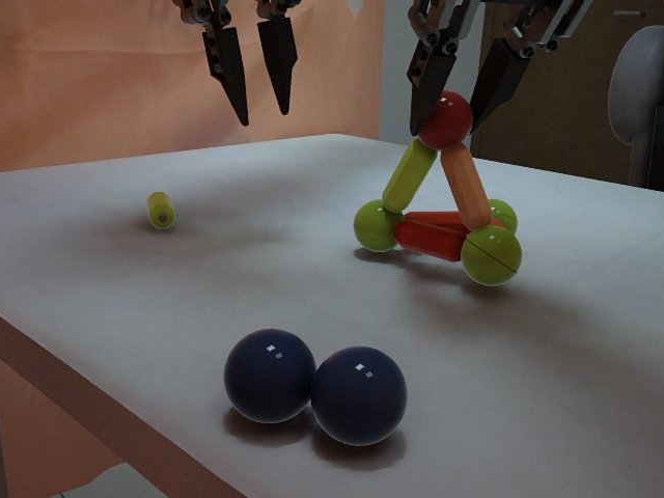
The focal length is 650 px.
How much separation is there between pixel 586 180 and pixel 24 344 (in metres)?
0.584

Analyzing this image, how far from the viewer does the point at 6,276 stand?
0.372 meters

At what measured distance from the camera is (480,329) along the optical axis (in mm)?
330

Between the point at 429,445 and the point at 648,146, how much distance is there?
0.653m

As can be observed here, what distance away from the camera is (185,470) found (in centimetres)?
22.9

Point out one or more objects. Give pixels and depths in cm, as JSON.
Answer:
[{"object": "short orange stick", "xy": [466, 185], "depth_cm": 37.0}, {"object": "yellow stick", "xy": [165, 208], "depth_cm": 46.2}, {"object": "blue ball", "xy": [268, 374], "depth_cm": 22.7}, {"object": "green ball", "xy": [483, 265], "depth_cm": 36.0}, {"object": "red stick", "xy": [449, 250], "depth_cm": 38.3}]

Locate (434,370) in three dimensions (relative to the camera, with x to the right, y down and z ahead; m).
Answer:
(0.045, 0.054, 0.287)

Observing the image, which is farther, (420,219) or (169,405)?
(420,219)

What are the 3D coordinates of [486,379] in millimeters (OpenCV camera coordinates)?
(67, 56, 282)

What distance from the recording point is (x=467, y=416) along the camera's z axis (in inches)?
9.98

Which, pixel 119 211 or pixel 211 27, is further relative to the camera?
pixel 119 211

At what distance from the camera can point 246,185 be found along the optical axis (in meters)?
0.609

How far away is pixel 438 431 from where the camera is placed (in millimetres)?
243

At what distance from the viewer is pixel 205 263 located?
40.6 centimetres

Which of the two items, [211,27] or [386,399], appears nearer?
[386,399]

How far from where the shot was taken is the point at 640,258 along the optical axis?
44.9 centimetres

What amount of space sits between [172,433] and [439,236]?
20.9 centimetres

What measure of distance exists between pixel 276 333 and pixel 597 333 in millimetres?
181
